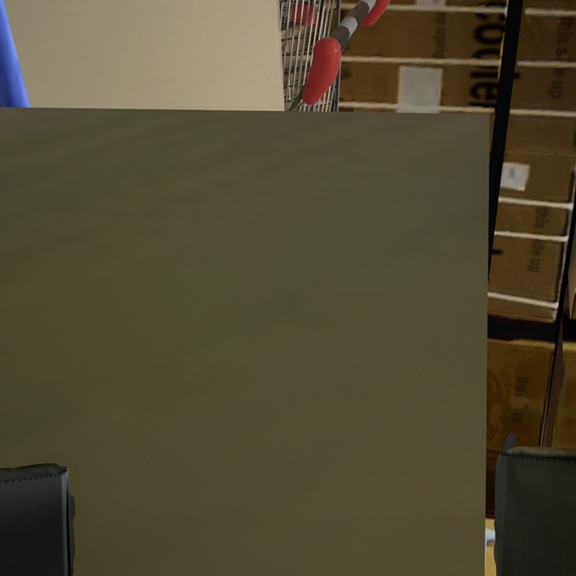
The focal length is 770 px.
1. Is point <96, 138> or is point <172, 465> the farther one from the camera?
point <96, 138>
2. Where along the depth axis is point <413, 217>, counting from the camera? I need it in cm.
14.1
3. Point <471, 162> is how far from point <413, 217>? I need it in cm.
2.8
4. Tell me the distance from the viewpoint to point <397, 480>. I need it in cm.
8.7
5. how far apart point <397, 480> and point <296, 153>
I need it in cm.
9.8
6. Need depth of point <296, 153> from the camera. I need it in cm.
16.9
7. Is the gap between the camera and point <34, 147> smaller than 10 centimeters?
no
